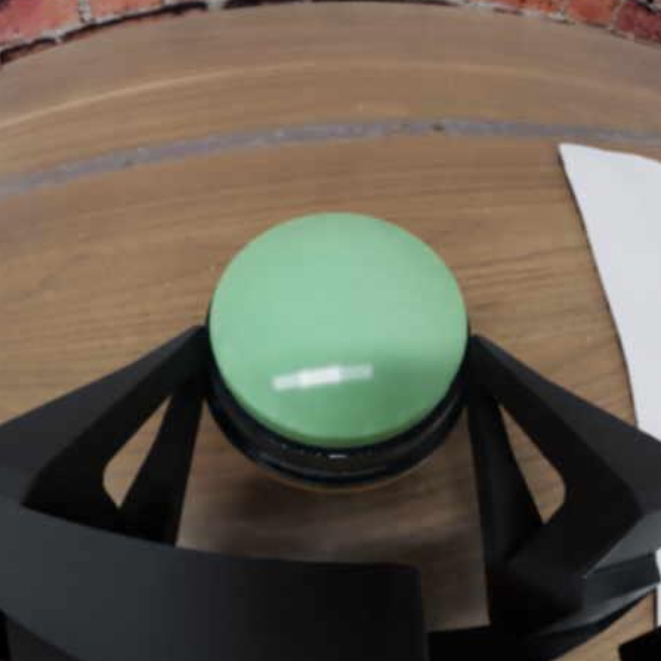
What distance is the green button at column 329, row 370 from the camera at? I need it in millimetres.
I'd say 98 millimetres.
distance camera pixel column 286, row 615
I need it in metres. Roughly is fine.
Around 0.04 metres.
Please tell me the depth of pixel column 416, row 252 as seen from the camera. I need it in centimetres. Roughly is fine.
About 12 centimetres from the camera.
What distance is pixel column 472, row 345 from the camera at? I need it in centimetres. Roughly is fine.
12 centimetres from the camera.
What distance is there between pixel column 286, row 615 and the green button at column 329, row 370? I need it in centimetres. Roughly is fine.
Approximately 6 centimetres.
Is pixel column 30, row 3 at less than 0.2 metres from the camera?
No
